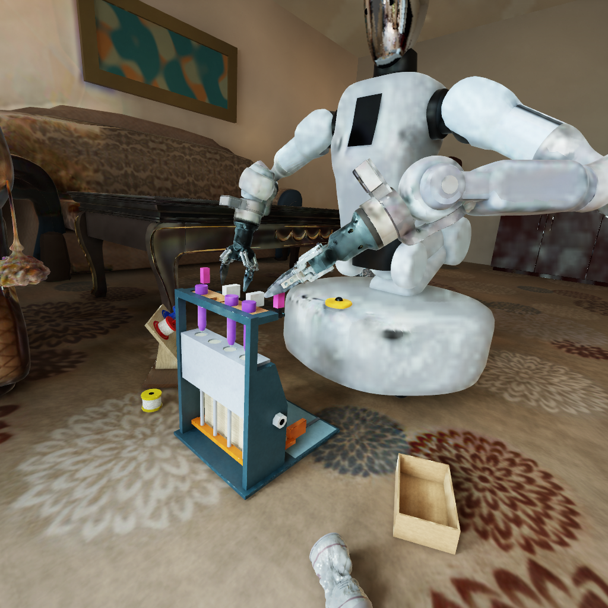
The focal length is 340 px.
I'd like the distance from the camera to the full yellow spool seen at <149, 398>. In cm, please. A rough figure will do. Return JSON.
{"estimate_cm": 83}
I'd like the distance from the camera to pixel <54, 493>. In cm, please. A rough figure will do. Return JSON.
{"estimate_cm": 59}
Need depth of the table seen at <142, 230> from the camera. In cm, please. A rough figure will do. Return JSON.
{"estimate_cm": 129}
